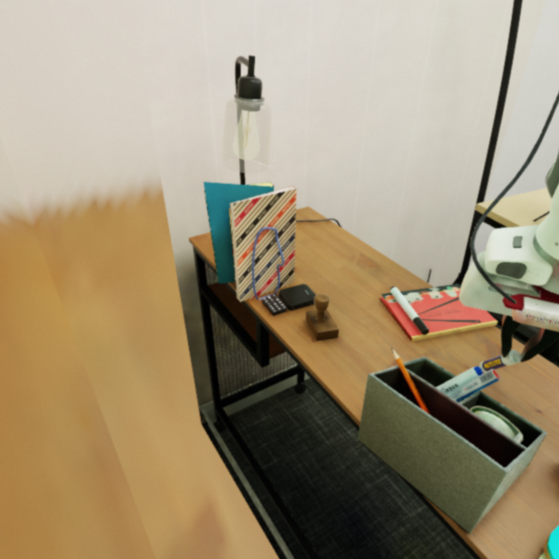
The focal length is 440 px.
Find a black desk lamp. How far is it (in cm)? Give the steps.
Pixel: (251, 143)
Opposite edges: (223, 120), (271, 119)
Size in the image = sqrt((271 - 223)**2 + (120 - 119)**2) = 48 px
Actual size ~ 9.0 cm
Depth = focal length * actual size / size in the image = 440 * 9.0 / 48 = 82.5 cm
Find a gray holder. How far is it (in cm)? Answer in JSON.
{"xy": [464, 466], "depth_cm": 48.1}
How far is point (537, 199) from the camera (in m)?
1.219
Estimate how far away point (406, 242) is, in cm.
164.8
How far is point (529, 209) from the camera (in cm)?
116.7
